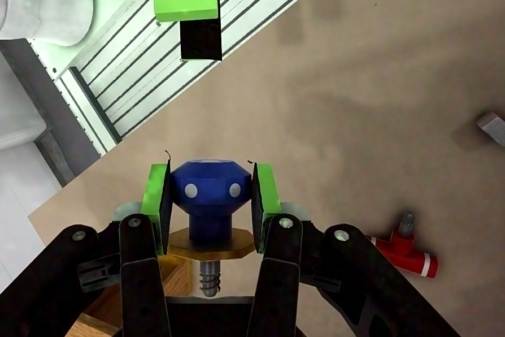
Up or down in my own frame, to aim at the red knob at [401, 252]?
down
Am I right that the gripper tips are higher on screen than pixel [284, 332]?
yes
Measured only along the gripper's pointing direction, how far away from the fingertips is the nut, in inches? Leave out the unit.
4
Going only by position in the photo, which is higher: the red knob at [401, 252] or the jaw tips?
the jaw tips
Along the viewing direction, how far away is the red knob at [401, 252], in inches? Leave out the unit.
13
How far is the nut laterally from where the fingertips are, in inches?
right by 8
